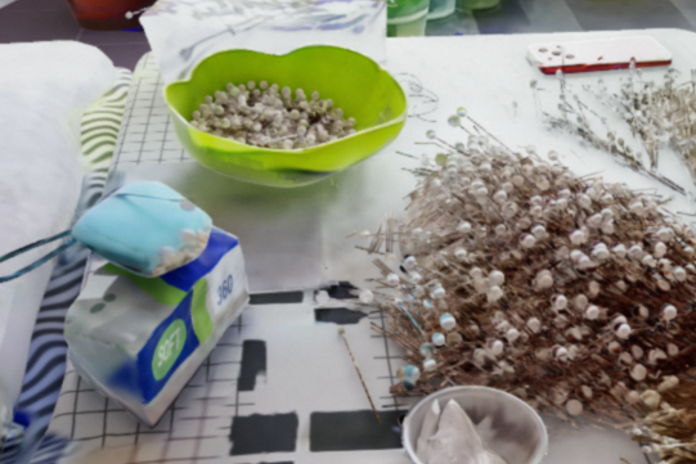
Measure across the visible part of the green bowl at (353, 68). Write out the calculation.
Physical size ≈ 22.1 cm
Edge pixels: (172, 122), (409, 108)
Size in the image = √((409 - 172)² + (122 - 108)²) = 237 px
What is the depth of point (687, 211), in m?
0.843
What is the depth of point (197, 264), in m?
0.663
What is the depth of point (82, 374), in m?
0.659
